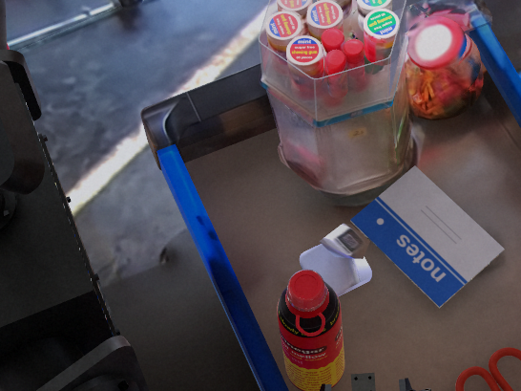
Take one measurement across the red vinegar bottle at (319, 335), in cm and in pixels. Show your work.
Real size: about 8.2 cm
Opposite edges: (281, 341), (342, 333)
Size in the image = sqrt((342 - 281)^2 + (341 - 333)^2) = 62 px
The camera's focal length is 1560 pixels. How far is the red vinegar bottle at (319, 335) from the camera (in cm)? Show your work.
Distance from the camera = focal length * real size / size in the image = 1560 * 8.2 / 62 = 206.3 cm
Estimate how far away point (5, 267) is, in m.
1.61
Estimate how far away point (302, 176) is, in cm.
236.7
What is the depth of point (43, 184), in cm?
166.7
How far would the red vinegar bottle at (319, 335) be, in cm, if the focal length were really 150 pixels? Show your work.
Distance from the camera = focal length * real size / size in the image = 150 * 8.2 / 62 = 19.8 cm
